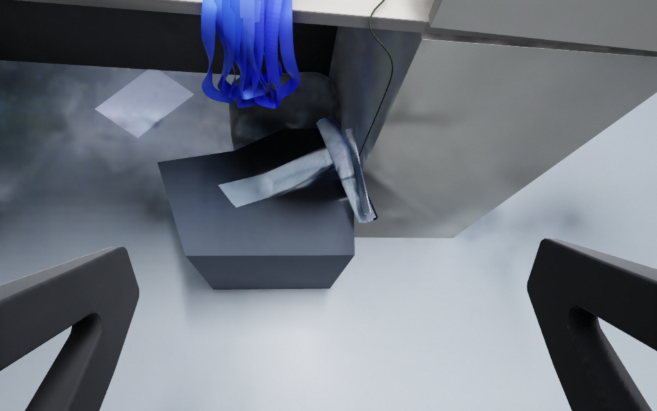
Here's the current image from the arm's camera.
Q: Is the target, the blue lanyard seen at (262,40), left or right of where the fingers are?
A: left
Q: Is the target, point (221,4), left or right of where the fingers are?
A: left
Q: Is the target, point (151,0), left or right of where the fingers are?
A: left
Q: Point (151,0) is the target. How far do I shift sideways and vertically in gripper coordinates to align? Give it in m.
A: left by 0.175; up by 0.042
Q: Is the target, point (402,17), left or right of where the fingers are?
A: right
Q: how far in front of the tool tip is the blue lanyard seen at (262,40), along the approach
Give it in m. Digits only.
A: 0.364
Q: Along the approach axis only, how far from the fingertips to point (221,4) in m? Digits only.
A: 0.366
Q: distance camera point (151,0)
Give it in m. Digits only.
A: 0.383
